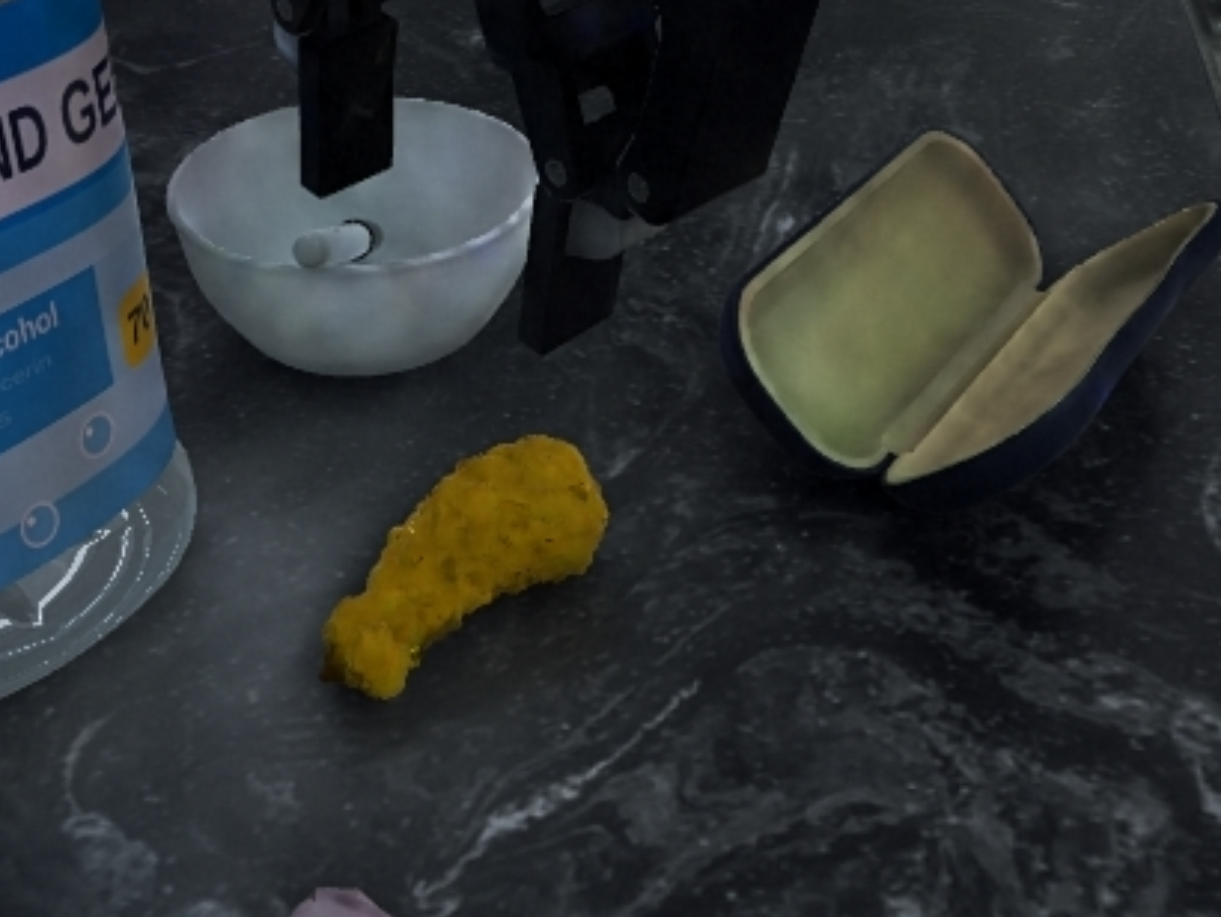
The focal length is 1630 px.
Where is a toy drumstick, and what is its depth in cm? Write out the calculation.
Position in the image: (540, 534)
Opposite edges: (321, 647), (589, 473)
Apparent size = sqrt((589 - 321)^2 + (647 - 473)^2) = 320 px
Actual size: about 8.0 cm
Depth = focal length * actual size / apparent size = 1630 * 8.0 / 320 = 40.8 cm
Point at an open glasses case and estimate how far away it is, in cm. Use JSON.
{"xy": [933, 239], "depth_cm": 52.8}
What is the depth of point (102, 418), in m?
0.383
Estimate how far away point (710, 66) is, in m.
0.254
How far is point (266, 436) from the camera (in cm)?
47.8
